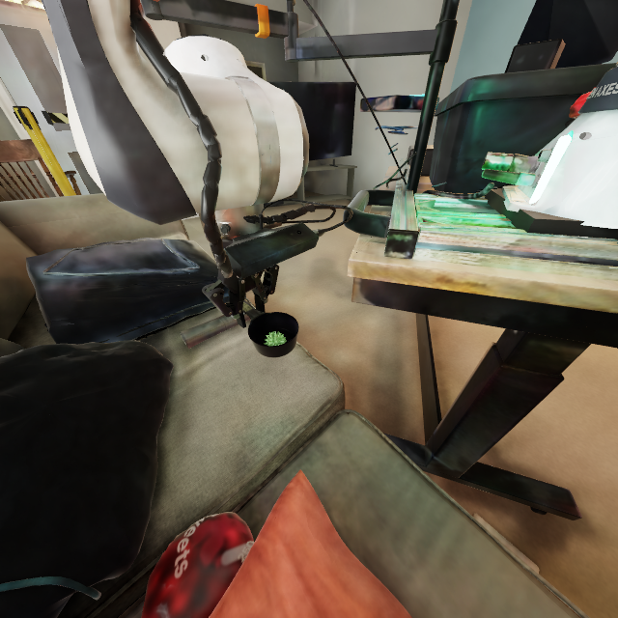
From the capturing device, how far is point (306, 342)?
1176 mm

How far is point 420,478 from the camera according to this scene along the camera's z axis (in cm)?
36.9

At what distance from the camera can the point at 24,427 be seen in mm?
305

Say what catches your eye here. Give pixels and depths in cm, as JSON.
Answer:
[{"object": "grey rectangular bar", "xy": [222, 321], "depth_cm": 61.8}]

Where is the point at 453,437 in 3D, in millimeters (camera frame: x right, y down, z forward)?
(326, 291, 519)

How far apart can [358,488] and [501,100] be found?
0.654m

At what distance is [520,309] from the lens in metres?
0.307

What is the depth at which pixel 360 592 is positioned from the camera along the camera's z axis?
0.687 ft

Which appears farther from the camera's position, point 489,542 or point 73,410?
point 73,410

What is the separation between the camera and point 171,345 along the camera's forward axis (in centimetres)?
59.2

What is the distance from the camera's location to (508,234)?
28.3 cm

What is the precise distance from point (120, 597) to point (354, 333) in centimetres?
107.4

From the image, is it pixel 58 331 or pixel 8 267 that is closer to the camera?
pixel 58 331

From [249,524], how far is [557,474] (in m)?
0.936

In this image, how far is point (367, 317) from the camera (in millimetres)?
1323

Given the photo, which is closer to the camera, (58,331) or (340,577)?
(340,577)

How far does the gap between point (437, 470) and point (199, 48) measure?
91.1 centimetres

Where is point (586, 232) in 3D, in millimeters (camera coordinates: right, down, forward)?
(325, -90, 268)
